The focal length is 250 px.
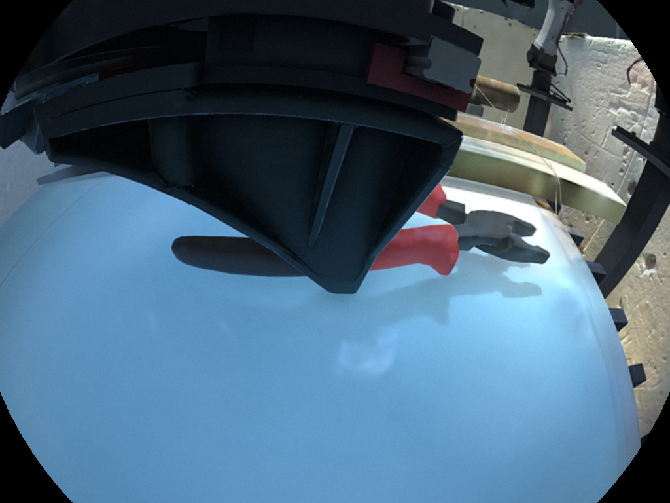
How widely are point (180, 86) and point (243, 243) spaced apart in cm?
6.9

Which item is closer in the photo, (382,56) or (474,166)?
(382,56)

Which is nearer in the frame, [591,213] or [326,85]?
[326,85]

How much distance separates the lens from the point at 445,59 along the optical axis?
1.03 inches

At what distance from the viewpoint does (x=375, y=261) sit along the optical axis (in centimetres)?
10.1

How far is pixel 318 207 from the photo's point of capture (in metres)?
0.063

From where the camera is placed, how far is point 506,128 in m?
0.266

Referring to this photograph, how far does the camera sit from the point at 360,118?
3.9cm

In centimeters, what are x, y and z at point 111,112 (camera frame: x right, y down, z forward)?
(-4.2, -2.6, 2.9)

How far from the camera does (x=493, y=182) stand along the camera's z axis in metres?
0.198

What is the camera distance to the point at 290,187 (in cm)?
6.6

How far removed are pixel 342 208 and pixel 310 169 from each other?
16 millimetres

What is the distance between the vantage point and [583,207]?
0.573 ft

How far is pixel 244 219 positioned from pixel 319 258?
31 millimetres

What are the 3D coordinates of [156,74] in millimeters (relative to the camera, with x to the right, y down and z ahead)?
(-29, -29, 26)

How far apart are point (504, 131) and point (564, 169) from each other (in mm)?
94

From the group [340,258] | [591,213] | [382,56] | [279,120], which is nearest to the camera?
[382,56]

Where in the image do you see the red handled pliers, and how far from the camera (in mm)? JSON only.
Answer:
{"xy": [436, 240], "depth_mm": 101}
